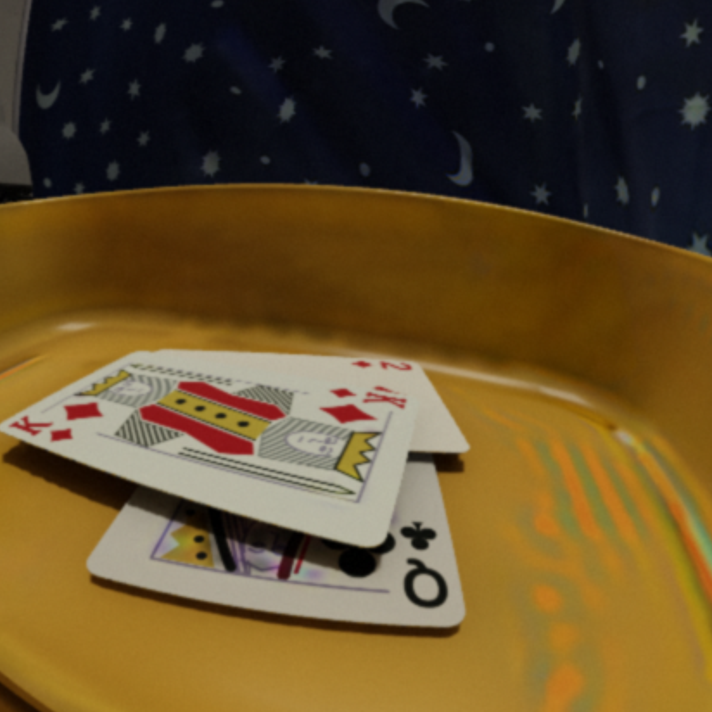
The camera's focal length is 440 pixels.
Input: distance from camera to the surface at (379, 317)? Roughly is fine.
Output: Roughly 0.16 metres
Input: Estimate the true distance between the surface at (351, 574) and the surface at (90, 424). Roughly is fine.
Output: Roughly 0.06 metres
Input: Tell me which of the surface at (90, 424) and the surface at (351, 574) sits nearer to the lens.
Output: The surface at (351, 574)
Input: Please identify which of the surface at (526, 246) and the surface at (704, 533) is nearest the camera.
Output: The surface at (704, 533)
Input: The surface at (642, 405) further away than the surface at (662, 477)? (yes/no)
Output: Yes
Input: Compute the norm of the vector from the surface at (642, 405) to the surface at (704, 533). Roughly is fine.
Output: Roughly 0.06 metres
